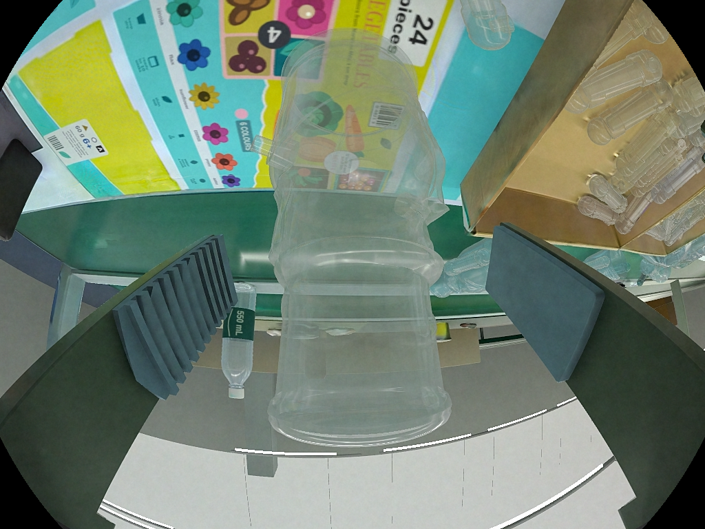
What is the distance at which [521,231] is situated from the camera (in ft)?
0.219

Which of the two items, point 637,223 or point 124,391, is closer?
point 124,391

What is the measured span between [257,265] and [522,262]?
18.05 inches

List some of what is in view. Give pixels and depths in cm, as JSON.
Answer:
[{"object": "water bottle", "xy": [242, 339], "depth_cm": 47.3}]

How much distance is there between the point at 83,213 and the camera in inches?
10.13

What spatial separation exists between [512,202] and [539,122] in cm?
13.3

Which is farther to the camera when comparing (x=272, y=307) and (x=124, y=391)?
(x=272, y=307)

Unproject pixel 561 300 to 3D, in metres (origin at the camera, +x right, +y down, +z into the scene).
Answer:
(0.044, 0.008, 0.045)

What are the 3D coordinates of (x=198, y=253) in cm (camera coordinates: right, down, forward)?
(-4.1, -0.3, 6.4)

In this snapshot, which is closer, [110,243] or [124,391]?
[124,391]

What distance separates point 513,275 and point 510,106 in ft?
0.501

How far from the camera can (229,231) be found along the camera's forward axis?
349 mm

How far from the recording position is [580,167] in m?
0.189

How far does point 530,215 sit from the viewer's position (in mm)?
228

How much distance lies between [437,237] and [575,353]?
1.172 feet

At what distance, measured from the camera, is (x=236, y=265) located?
0.463 meters

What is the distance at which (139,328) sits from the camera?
0.131ft

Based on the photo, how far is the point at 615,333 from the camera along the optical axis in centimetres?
3.1
